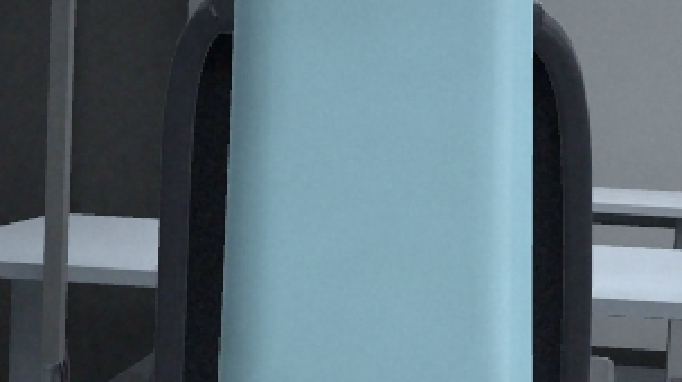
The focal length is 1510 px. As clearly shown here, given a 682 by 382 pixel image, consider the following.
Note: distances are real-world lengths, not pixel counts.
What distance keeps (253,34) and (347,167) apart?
0.012 metres

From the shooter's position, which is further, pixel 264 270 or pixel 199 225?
pixel 199 225

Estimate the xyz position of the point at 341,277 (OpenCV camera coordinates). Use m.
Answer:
(0.000, 0.005, 0.095)

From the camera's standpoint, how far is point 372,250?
96 millimetres

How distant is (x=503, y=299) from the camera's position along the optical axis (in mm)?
95

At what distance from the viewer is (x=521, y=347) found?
0.309ft

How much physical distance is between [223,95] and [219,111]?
0.70 inches

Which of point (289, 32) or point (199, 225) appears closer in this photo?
point (289, 32)

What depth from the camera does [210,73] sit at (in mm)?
1507

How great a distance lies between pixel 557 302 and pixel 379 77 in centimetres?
146.4

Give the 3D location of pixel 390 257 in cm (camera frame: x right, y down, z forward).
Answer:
(0.3, 0.4, 9.6)

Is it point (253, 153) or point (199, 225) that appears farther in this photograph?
point (199, 225)

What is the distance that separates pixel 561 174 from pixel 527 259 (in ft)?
4.646

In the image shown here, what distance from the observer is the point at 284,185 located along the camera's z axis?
99 millimetres

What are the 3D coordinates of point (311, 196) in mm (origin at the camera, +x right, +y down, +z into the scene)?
(-2, 0, 98)

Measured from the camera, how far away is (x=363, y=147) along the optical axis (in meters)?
0.100

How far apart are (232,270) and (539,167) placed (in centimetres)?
141.2

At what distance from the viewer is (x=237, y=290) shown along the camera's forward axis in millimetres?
96

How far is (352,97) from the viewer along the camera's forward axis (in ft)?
0.333

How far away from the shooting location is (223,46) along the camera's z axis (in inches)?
58.72
